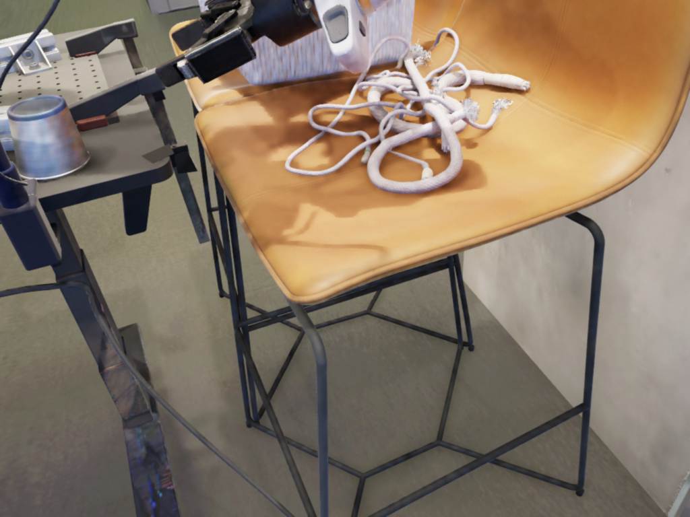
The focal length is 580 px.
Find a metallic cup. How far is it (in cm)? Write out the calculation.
Position in the image: (34, 132)
Endpoints: (40, 95), (57, 178)
Size in the image = √((57 - 40)² + (178 - 95)²) = 85 px
True size ≈ 9.1 cm
Depth = focal length × true size / size in the image = 580 × 9.1 / 85 = 62.1 cm
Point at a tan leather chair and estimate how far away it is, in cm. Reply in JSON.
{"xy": [331, 242], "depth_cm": 56.8}
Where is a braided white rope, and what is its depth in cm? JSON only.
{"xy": [468, 106], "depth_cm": 72.1}
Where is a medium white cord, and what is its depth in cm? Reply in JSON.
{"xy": [404, 88], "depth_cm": 82.0}
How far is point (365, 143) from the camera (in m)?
0.733
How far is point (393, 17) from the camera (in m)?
0.886
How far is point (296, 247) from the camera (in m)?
0.574
